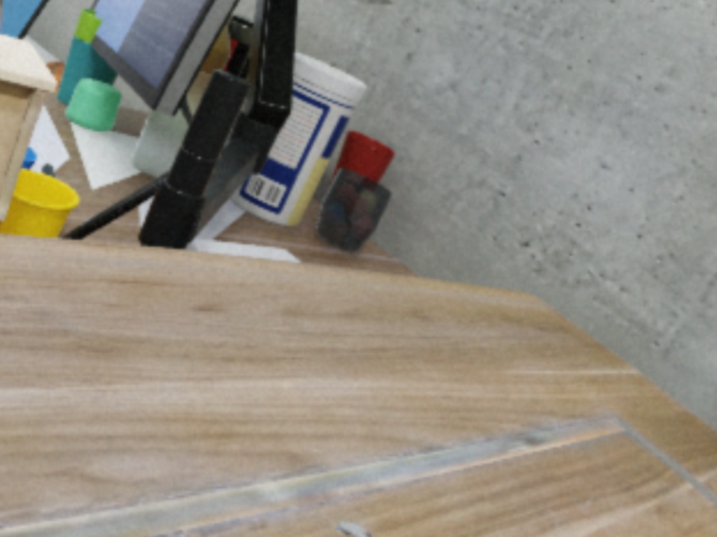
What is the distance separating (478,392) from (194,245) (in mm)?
343

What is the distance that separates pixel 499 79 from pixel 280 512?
877 millimetres

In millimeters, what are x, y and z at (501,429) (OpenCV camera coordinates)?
(103, 116, 576)

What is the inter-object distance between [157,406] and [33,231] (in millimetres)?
342

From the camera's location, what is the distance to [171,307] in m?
0.52

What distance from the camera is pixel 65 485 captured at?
0.32 m

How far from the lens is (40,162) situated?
90.6cm

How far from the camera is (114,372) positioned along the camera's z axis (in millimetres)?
414

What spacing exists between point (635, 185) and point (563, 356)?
0.895 feet

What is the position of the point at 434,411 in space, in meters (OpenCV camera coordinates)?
(0.052, 0.098, 0.552)

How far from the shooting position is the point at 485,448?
1.750ft

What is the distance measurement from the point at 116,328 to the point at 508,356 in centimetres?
40.3

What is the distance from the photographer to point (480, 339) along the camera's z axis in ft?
2.46

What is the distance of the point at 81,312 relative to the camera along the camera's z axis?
457 millimetres

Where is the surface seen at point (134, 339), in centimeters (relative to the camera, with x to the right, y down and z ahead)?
(-12.8, 3.8, 45.6)

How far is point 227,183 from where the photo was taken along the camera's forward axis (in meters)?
0.75

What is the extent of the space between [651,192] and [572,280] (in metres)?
0.15

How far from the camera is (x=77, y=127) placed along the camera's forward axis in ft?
3.62
